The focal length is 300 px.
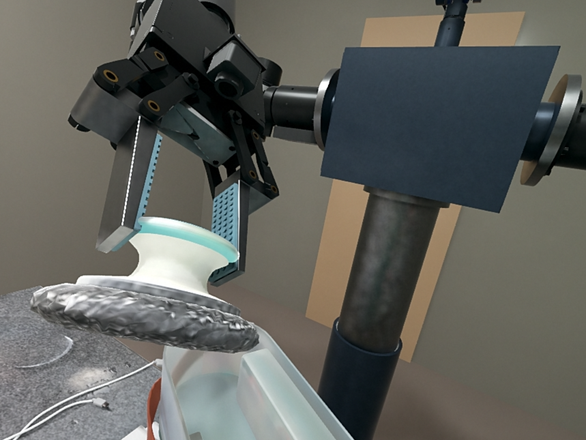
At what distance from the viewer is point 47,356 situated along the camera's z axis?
50.5 cm

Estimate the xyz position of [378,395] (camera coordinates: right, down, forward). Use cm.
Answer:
(18.4, 37.8, 61.6)

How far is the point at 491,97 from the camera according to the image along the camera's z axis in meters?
0.442

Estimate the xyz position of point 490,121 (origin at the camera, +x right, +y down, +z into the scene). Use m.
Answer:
(0.290, -0.144, 0.445)

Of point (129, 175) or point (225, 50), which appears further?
point (225, 50)

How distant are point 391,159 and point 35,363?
698 mm

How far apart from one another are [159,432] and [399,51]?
0.585m

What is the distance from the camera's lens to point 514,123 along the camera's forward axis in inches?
16.97

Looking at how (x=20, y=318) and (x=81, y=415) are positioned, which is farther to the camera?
(x=20, y=318)

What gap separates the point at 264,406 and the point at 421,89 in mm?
495

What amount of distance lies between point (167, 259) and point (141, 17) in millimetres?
514

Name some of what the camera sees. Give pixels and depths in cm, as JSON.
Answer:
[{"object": "white cable", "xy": [157, 361], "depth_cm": 53.5}, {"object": "round scrubber", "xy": [174, 271], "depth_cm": 12.2}]

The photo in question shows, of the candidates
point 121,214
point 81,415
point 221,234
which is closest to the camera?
point 121,214

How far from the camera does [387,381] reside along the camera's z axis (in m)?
0.617

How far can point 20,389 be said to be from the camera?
1.425 feet

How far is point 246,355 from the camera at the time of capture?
24.4cm

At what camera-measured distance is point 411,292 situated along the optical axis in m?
0.585

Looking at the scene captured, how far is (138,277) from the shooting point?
118mm
